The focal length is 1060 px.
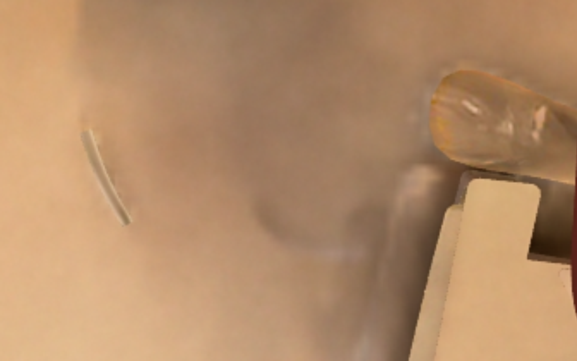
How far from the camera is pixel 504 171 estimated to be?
0.333 meters

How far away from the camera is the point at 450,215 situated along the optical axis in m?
0.312

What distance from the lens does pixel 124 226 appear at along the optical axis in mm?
343

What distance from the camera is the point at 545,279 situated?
1.021 feet

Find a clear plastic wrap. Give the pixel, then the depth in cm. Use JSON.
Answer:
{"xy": [490, 138], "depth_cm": 31.3}

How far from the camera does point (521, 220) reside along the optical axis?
0.309m

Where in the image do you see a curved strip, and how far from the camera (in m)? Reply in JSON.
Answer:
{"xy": [102, 174], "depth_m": 0.339}

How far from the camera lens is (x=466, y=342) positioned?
0.316 metres

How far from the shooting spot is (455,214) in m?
0.312

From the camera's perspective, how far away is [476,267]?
312mm
